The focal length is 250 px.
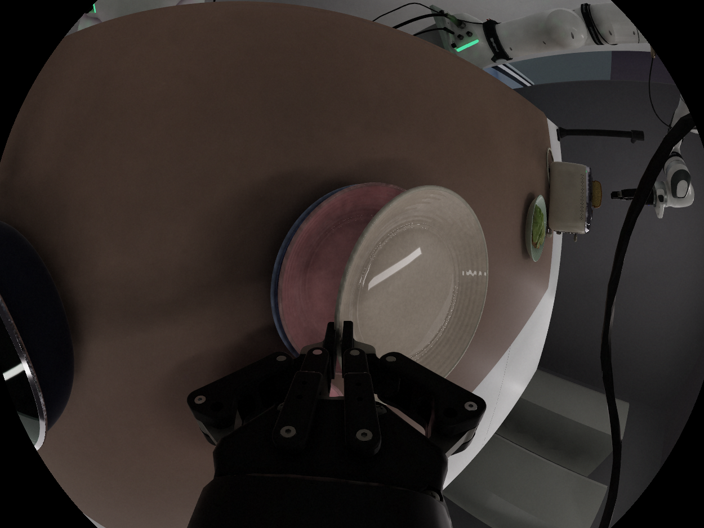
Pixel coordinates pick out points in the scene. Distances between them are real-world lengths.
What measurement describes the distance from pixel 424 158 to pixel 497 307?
0.43m

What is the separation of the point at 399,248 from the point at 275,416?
162 mm

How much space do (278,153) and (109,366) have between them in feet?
0.82

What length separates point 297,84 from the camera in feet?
0.65

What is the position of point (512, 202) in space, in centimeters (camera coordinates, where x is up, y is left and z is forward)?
(14.6, -38.2, 50.9)

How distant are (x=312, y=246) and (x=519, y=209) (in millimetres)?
575

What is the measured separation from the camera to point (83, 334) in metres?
0.12

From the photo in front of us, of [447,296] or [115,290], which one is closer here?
[115,290]

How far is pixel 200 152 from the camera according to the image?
16.6 cm

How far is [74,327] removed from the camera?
11.8 cm

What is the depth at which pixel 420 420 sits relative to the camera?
0.10m

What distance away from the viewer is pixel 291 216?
0.735 ft

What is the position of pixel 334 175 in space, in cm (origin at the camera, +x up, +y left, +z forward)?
(8.8, 1.8, 24.0)

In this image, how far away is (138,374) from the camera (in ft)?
0.52

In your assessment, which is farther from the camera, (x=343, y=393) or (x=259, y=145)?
(x=343, y=393)

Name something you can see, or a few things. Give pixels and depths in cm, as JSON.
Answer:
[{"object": "cream toaster", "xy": [569, 193], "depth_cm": 64.3}, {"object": "green lettuce leaf", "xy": [538, 229], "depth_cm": 56.2}]

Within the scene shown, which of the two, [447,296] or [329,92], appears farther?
[447,296]

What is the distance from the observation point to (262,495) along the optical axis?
1.31 inches
